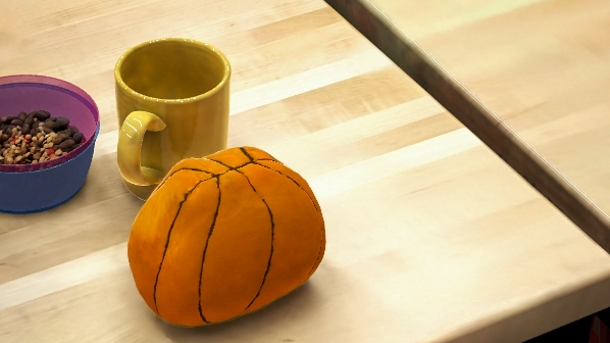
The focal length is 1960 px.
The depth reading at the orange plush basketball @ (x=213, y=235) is 1.32 m.
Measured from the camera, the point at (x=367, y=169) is 1.54 m away.
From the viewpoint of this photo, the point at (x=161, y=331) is 1.38 m away.
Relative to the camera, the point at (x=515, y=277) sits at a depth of 1.44 m.
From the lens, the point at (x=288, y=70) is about 1.65 m away.
